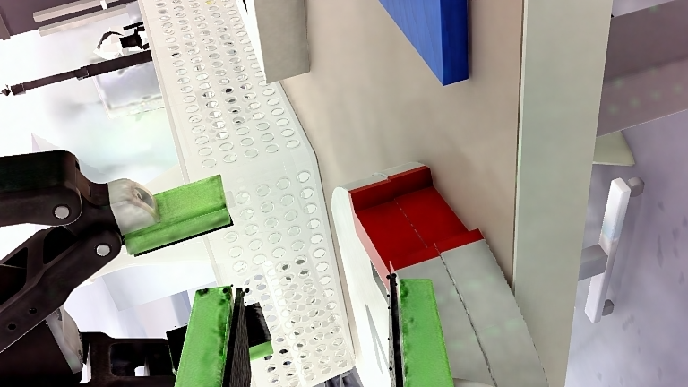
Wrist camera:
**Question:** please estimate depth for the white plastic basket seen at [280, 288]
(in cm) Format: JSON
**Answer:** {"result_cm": 49.0}

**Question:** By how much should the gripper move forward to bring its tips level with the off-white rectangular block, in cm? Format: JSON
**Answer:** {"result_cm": 22.1}

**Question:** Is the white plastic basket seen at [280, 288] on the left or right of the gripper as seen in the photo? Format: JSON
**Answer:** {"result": "left"}

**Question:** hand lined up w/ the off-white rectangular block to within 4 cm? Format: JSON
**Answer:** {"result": true}

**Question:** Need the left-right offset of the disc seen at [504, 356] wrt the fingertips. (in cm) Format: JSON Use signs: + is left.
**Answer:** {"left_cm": -4.2}

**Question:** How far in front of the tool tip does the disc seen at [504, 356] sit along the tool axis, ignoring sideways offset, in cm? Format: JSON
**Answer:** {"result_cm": 1.7}

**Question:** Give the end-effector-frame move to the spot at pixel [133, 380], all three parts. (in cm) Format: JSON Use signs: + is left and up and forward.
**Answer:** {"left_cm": 7.0, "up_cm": -10.8, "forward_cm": 10.2}

